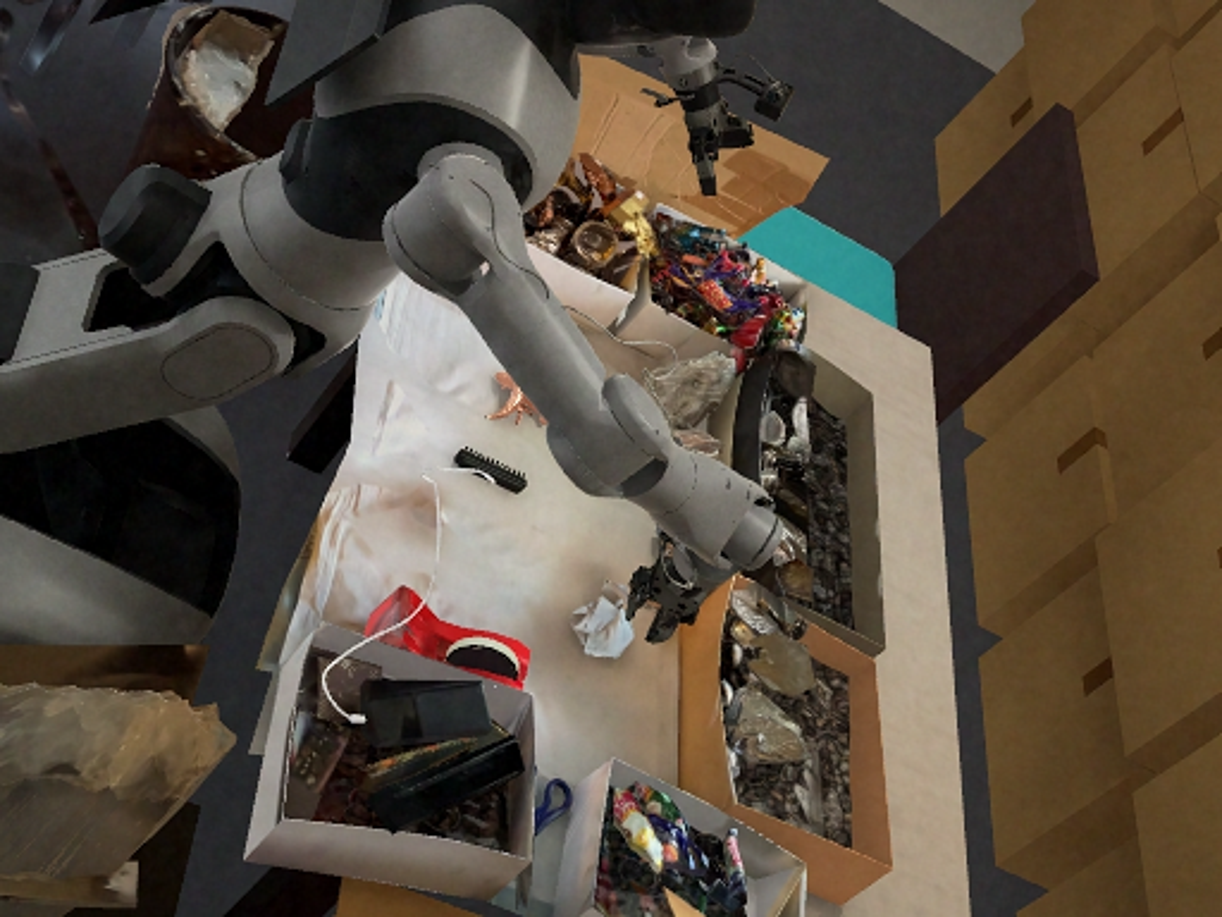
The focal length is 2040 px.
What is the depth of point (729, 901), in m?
2.405
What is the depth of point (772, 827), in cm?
251.8
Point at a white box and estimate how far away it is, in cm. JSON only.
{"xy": [352, 858], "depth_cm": 221.4}
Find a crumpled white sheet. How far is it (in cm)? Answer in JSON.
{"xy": [609, 605], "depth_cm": 267.2}
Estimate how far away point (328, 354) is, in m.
2.625
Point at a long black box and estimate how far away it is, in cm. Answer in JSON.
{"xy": [399, 805], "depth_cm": 219.6}
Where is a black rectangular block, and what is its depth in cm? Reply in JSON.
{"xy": [392, 705], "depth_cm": 228.5}
